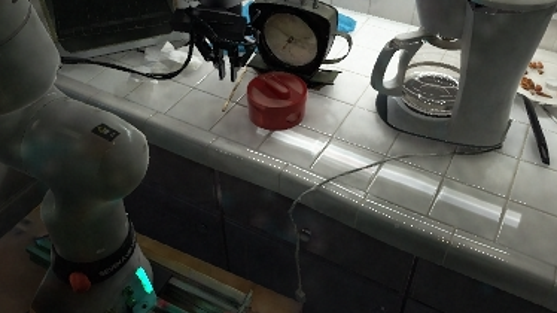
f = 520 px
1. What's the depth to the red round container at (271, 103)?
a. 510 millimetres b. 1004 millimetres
b
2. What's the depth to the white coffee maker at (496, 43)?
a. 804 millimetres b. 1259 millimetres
a
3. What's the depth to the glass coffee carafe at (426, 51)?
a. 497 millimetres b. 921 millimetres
b
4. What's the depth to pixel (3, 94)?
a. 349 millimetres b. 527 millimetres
b
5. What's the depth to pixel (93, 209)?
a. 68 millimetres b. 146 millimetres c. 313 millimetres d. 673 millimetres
d
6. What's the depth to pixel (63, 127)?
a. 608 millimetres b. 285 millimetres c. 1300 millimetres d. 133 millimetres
a
